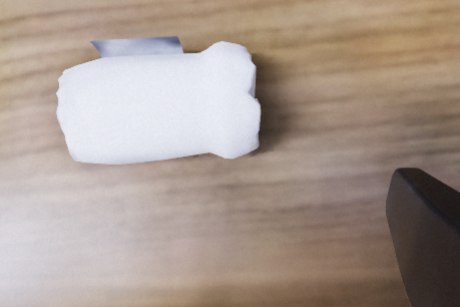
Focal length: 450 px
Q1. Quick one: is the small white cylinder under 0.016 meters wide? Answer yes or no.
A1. No.

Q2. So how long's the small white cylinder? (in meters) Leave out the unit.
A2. 0.054

